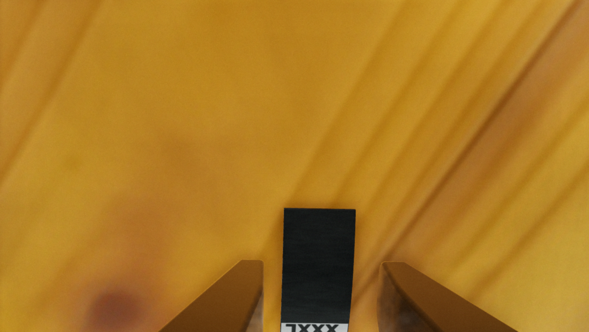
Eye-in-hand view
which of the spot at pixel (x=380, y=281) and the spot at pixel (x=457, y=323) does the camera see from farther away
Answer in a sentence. Out of the spot at pixel (x=380, y=281) and the spot at pixel (x=457, y=323), the one further from the camera is the spot at pixel (x=380, y=281).
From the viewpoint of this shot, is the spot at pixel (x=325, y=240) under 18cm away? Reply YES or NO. YES.
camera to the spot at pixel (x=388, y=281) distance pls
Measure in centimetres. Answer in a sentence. Looking through the camera, the spot at pixel (x=388, y=281) is about 10.2cm away.
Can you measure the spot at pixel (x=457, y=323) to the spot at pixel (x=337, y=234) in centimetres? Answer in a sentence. distance from the spot at pixel (x=457, y=323) to the spot at pixel (x=337, y=234) is roughly 3.4cm
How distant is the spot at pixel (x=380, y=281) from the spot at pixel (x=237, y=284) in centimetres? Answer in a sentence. The distance separating the spot at pixel (x=237, y=284) and the spot at pixel (x=380, y=281) is roughly 2.7cm.
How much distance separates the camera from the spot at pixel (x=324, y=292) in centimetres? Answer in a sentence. The camera sees the spot at pixel (x=324, y=292) at a depth of 11.5cm.
